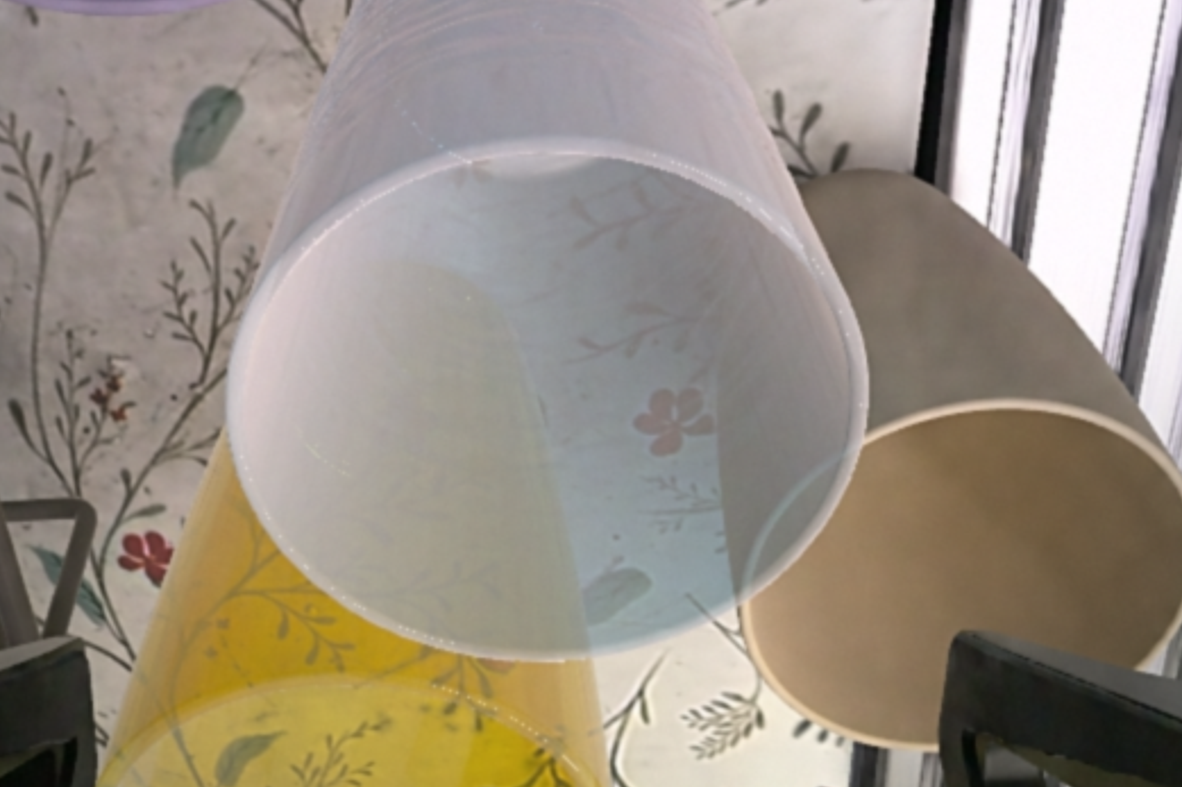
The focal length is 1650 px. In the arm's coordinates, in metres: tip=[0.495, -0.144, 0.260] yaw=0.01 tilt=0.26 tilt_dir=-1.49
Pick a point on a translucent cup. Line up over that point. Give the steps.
Translucent cup: at (543, 148)
Spot straight below the gripper: (505, 57)
Error right in the image ~ 0.003 m
Error up in the image ~ 0.045 m, ignoring height (the point only appears below the landing spot because of the viewpoint)
Image right, in the arm's axes = (cos(yaw), sin(yaw)) = (cos(0.01), sin(0.01)) = (1.000, 0.010)
Image up, in the arm's axes = (-sin(yaw), cos(yaw)) = (-0.010, 1.000)
Move = error right * image right + error up * image up = 0.003 * (1.000, 0.010) + 0.045 * (-0.010, 1.000) = (0.003, 0.045) m
Target = tip + move = (0.495, -0.144) + (0.003, 0.045) = (0.498, -0.099) m
Distance to move = sqrt(0.003**2 + 0.045**2) = 0.045 m
Lined up before the move (within 0.02 m)? 0.045 >= 0.02, so no
